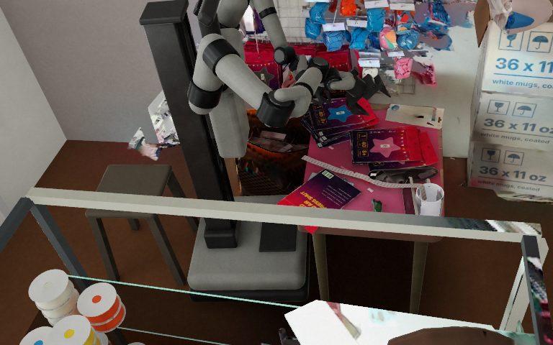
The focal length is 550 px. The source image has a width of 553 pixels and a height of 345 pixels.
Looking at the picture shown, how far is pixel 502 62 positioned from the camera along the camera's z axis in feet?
6.60

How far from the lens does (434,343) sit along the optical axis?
45.37 inches

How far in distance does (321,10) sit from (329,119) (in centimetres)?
44.0

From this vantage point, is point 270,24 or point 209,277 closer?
point 270,24

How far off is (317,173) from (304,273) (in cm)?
46.7

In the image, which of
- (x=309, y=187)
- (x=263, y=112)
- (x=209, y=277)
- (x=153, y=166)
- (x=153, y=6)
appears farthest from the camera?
(x=153, y=166)

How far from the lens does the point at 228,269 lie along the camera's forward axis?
7.117ft

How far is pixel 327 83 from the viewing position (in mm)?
1644

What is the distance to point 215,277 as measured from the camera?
2.16 metres

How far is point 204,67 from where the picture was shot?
4.974 ft

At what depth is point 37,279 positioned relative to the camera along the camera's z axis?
55.23 inches

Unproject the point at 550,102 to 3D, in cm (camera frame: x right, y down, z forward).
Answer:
(103.7, -26.6, 207.1)

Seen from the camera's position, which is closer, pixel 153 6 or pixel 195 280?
pixel 153 6

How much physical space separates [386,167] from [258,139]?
3.102 feet

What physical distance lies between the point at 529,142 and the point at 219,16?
1408 mm

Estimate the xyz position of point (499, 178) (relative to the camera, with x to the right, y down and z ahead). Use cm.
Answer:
(102.4, 2.8, 251.5)

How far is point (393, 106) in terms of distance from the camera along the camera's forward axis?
2125mm
